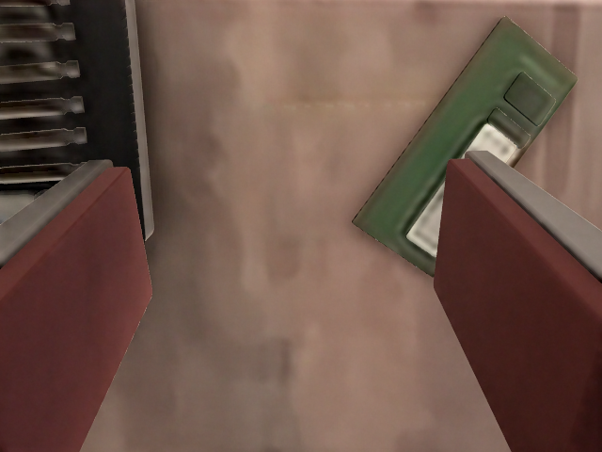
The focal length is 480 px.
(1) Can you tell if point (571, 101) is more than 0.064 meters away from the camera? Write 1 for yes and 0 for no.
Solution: 1
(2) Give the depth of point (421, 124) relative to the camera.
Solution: about 0.135 meters
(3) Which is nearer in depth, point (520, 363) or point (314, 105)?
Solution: point (520, 363)
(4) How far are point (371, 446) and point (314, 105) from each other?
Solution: about 0.102 meters
